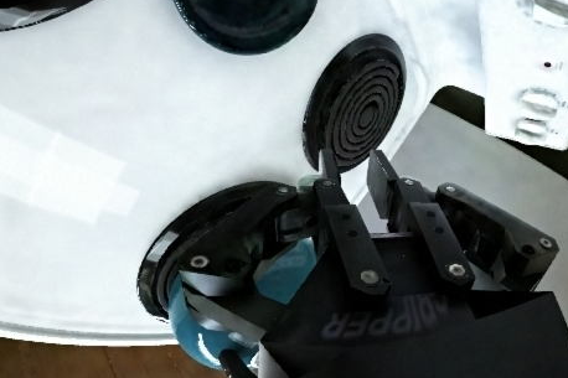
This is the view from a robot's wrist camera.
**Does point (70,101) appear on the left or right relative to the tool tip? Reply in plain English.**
Horizontally, point (70,101) is offset from the gripper to the left.

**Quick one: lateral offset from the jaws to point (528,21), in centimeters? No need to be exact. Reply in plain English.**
To line the gripper up with point (528,21), it needs to move 17 cm right.

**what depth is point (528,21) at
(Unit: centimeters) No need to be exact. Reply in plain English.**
Point (528,21) has a depth from the camera of 20 cm.

